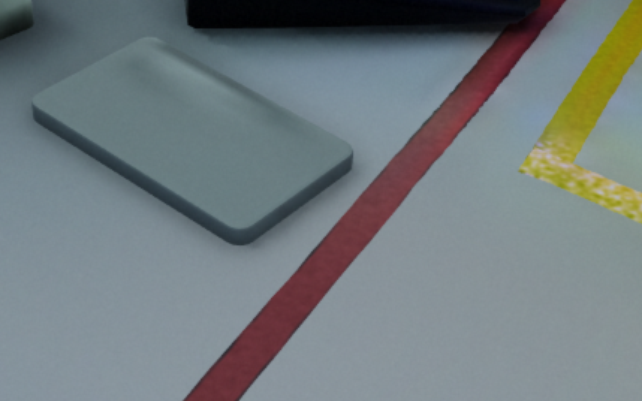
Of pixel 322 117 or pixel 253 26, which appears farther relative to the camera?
pixel 253 26

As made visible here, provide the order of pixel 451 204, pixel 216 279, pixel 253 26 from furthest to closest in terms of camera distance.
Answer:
pixel 253 26 > pixel 451 204 > pixel 216 279

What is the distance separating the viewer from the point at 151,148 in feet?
1.403

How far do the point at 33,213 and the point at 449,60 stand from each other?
0.585 feet

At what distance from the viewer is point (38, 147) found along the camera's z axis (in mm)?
437

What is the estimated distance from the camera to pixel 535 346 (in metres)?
0.376

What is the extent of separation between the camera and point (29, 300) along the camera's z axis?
0.380 metres

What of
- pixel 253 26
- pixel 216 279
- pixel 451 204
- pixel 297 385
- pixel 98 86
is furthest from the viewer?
pixel 253 26

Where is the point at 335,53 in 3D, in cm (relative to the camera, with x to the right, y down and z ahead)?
(0.6, -5.8, 49.3)

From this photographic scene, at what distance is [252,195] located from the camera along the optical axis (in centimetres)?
41.2

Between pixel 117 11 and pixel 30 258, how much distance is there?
14.8 centimetres

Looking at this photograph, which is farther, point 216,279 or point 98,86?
point 98,86

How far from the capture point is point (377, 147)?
44.8cm

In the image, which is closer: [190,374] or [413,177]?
[190,374]

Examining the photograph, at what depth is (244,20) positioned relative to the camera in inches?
19.54

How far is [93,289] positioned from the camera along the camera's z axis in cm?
38.5

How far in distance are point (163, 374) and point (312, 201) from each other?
0.300 ft

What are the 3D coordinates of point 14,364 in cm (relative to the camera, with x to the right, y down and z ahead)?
(-8.9, 4.8, 36.0)

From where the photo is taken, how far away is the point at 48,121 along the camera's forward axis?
44.2cm

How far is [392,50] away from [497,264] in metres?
0.127

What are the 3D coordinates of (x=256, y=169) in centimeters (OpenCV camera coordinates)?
(-2.2, -1.0, 42.2)

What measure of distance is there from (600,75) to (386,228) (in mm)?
131

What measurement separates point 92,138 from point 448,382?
0.154 meters
